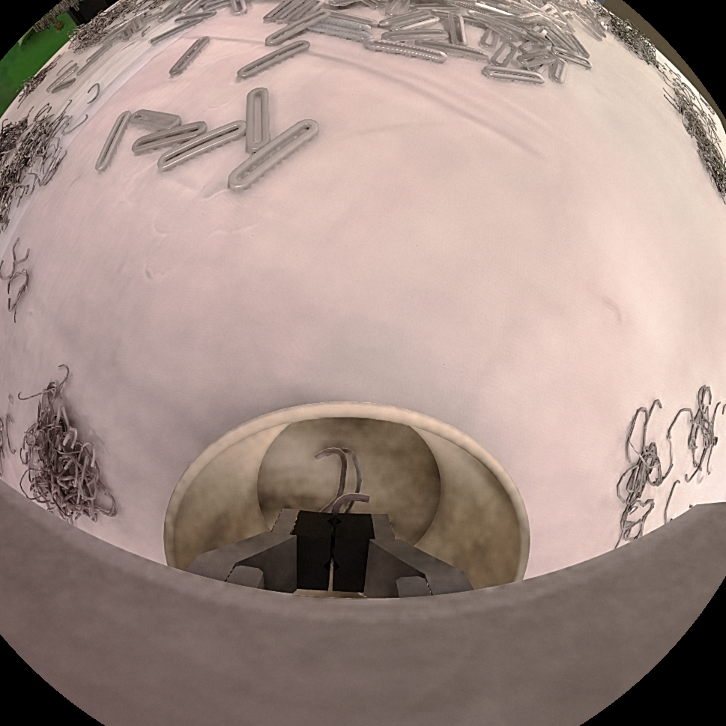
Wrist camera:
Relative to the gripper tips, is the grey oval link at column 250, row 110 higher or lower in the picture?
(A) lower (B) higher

(B) higher

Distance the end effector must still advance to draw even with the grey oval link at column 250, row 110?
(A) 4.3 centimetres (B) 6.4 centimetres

(A) 4.3 centimetres

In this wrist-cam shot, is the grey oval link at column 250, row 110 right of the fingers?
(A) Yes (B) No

(B) No

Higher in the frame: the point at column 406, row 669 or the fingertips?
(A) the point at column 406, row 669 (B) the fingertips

(B) the fingertips

